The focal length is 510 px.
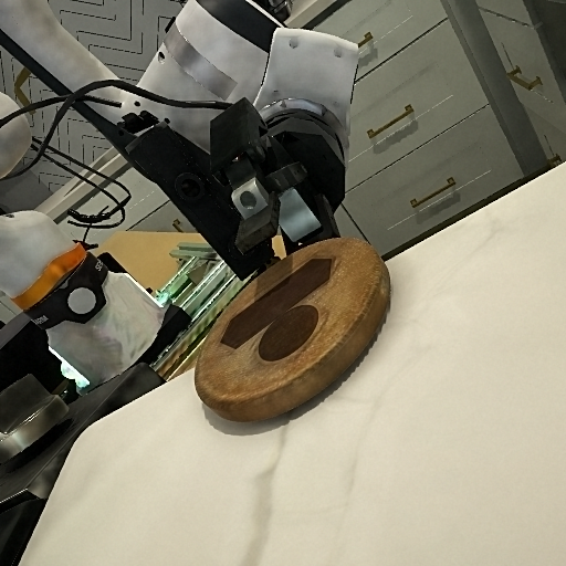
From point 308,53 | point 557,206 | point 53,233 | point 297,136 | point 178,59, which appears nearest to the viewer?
point 557,206

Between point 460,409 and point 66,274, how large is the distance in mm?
613

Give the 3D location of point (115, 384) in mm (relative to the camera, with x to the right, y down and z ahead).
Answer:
(-118, 71, 359)

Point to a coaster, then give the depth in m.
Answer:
(315, 341), 0.193 m

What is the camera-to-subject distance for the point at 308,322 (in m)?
0.206

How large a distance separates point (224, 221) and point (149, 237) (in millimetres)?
1064

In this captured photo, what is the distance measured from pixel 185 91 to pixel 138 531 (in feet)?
1.148

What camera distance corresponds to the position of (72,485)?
0.818ft

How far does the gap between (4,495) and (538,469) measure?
263 mm

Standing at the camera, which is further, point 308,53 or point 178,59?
point 178,59

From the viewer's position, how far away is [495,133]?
153.6 cm

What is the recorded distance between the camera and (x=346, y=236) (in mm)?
1748

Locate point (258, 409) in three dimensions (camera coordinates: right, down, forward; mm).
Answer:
(-9, 47, 189)

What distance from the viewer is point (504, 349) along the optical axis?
5.91 inches

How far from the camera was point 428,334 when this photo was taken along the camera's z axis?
0.174m

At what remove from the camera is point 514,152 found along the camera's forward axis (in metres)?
1.584

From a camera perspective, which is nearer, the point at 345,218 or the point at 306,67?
the point at 306,67

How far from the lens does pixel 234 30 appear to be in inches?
15.99
